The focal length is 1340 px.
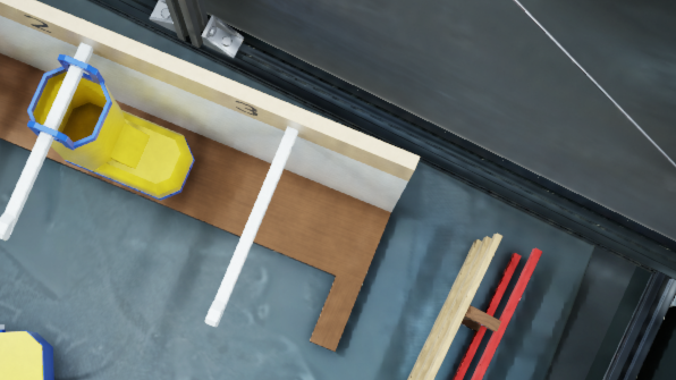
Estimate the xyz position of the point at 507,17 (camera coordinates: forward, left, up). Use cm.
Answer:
(74.1, -9.4, 9.5)

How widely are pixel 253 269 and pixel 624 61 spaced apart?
44.4 cm

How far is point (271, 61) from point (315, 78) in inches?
1.51

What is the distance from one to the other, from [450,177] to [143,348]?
28.4 cm

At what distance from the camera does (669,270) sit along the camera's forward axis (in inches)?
42.21

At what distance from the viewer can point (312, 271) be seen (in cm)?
108.2

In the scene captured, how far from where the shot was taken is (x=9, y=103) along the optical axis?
1.081 meters

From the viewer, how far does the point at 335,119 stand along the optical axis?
110.1cm

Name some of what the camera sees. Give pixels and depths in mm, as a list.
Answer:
- toy [47,349]: 1039 mm
- boot [124,135]: 995 mm

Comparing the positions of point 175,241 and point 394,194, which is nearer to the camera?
point 394,194

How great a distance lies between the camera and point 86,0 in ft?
3.636

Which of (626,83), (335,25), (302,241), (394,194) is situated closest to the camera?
(626,83)

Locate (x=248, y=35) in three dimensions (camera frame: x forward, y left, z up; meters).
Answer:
(1.096, 0.073, 0.126)

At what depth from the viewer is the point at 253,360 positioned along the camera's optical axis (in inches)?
42.14

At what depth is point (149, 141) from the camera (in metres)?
1.006

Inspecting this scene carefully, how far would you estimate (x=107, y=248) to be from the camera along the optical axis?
1079 mm

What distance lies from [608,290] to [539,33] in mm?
401
